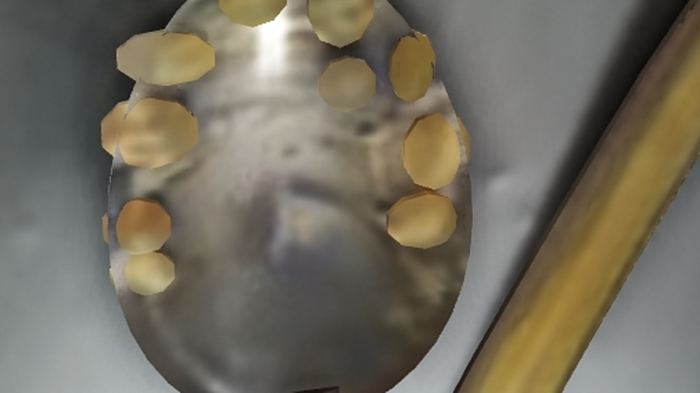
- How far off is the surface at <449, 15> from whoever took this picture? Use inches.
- ~5.9in
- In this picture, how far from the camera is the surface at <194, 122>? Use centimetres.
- ~13.8cm
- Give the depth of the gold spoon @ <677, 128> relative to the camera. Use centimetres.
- ~15.6cm
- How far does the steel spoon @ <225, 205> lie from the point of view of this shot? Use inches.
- ~5.9in
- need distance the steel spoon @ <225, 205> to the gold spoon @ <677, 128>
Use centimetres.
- ~6.3cm
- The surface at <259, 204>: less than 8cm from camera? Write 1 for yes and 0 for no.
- 0
